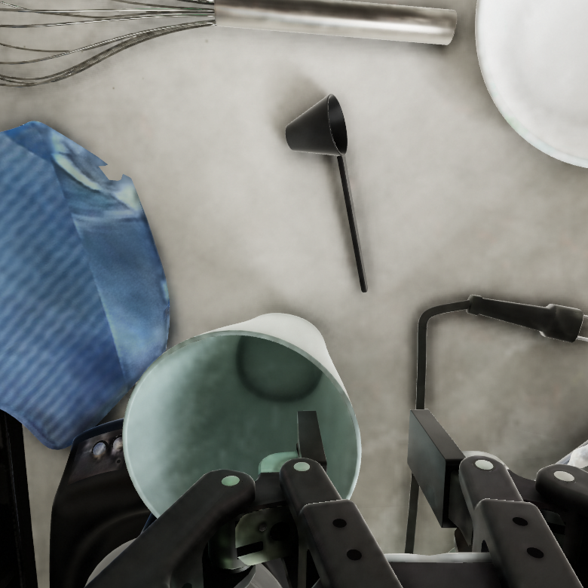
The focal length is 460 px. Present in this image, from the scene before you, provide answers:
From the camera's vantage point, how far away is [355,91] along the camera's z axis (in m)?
0.266

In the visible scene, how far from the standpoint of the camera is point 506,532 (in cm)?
8.6

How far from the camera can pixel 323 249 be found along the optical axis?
27.9 cm

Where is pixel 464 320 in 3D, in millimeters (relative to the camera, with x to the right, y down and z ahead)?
(103, 16, 276)

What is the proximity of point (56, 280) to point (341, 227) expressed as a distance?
0.174m

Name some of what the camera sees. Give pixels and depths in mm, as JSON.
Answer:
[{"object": "black measuring scoop", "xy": [317, 126], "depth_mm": 244}, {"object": "black power cable", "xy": [537, 320], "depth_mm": 259}, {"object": "steel whisk", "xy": [297, 7], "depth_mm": 240}, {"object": "blue cloth", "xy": [12, 221], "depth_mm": 267}]

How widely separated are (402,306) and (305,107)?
13.0cm

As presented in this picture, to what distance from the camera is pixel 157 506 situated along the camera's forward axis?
17.2 cm

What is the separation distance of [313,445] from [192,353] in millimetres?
85

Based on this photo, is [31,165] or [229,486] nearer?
[229,486]

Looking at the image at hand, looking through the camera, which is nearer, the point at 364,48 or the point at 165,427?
the point at 165,427

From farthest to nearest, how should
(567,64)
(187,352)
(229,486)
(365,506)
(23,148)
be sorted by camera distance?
(365,506)
(23,148)
(567,64)
(187,352)
(229,486)

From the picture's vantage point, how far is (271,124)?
272 mm

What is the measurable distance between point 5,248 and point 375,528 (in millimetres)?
288

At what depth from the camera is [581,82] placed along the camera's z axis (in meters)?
0.249

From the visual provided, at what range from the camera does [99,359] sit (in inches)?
11.52

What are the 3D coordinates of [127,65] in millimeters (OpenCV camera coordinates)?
(-97, -133, 276)

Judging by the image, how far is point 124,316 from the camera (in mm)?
289
